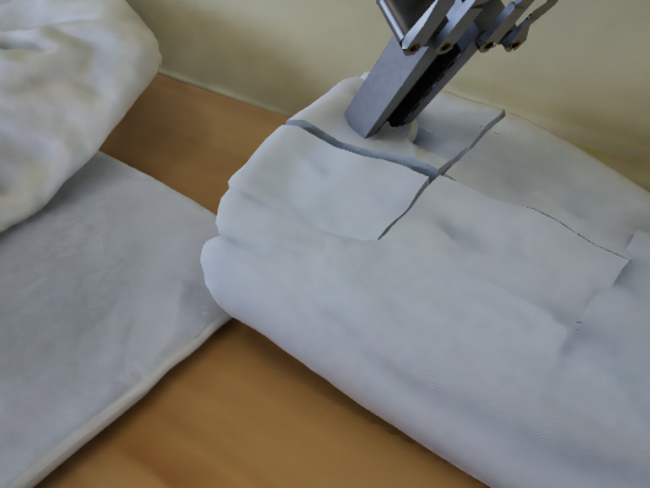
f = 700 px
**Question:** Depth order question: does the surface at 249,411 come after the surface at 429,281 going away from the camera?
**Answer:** Yes

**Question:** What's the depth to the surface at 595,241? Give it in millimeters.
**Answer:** 318 millimetres

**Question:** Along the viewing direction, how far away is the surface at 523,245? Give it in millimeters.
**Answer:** 312 millimetres

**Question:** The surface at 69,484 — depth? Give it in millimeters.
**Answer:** 345 millimetres

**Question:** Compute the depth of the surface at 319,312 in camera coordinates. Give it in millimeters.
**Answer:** 349 millimetres

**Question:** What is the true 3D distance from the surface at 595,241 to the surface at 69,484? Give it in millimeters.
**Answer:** 280 millimetres

